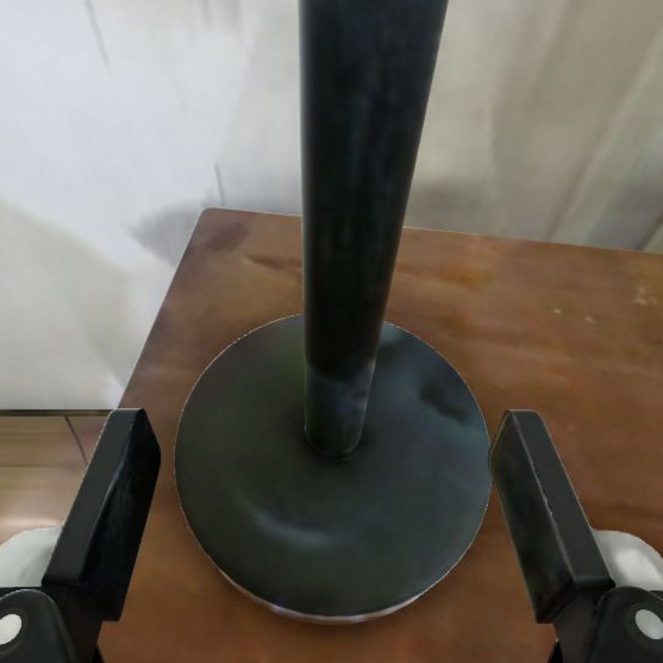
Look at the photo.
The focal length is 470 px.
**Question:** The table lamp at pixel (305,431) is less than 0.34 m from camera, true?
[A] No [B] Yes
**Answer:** B

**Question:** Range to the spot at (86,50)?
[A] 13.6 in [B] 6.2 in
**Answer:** A

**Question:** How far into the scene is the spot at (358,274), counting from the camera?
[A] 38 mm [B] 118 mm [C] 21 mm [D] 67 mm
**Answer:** B

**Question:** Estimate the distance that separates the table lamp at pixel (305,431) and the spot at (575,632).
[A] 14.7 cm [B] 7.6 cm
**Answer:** A

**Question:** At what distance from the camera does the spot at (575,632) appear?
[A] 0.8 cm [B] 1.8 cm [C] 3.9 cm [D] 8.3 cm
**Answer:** D

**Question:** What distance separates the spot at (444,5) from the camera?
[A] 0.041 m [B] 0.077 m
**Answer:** B

